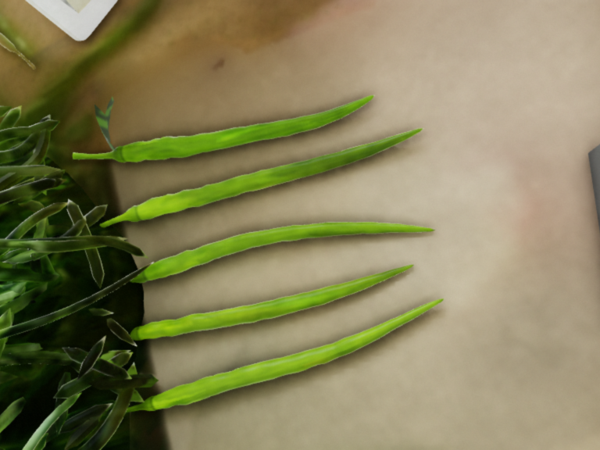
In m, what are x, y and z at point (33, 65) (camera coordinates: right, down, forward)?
(-0.284, -0.171, 0.542)

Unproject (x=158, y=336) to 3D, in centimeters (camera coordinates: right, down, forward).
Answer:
(-13.0, 10.2, 47.2)

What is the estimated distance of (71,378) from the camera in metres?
0.430

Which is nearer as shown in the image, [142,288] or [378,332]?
[378,332]

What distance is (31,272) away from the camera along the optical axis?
1.401 feet

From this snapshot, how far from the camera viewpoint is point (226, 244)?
0.467m

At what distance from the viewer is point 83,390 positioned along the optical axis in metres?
0.440

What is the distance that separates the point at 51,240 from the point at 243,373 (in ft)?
0.641

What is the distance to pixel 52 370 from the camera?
16.53 inches

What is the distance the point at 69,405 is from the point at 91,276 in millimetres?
110

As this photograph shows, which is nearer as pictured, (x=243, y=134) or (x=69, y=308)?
(x=69, y=308)

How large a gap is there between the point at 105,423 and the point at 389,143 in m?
0.335

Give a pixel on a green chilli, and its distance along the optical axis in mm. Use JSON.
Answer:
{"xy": [181, 151], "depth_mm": 487}

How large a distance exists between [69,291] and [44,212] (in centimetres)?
7.2

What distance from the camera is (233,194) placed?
47.8cm

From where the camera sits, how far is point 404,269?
448 millimetres

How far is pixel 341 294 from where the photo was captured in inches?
17.72
